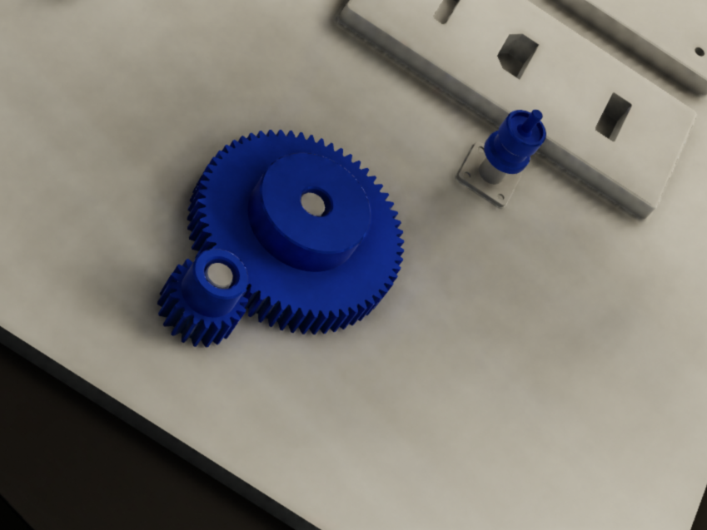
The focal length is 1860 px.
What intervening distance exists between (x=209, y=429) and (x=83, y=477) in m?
0.04

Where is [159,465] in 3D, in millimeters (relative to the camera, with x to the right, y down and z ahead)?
(-51, 53, 488)

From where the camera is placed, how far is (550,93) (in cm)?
59.4

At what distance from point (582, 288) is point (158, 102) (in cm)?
14.0

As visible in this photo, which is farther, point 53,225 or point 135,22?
point 135,22

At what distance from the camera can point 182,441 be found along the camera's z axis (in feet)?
1.59

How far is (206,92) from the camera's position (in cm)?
54.9

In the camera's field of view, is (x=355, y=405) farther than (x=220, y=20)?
No

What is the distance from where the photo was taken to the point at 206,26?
563 millimetres

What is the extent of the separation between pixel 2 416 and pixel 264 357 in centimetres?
7.4

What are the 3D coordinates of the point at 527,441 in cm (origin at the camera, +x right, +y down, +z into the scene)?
(5.0, 5.0, 52.9)

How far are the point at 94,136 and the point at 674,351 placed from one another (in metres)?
0.19

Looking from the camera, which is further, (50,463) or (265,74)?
(265,74)

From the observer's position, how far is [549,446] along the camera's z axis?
53.1 centimetres

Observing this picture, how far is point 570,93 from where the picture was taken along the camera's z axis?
597 mm

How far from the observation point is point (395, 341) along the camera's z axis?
52.9cm

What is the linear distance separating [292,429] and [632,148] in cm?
16.4

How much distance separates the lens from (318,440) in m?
0.50

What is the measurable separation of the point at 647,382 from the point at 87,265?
0.568 ft

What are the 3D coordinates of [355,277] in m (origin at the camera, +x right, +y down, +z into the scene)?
(0.000, 0.004, 0.523)

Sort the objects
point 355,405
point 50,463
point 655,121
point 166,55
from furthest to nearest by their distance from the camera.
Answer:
point 655,121, point 166,55, point 355,405, point 50,463

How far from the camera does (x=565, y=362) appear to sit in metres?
0.55

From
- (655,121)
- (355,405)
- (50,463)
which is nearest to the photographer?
(50,463)
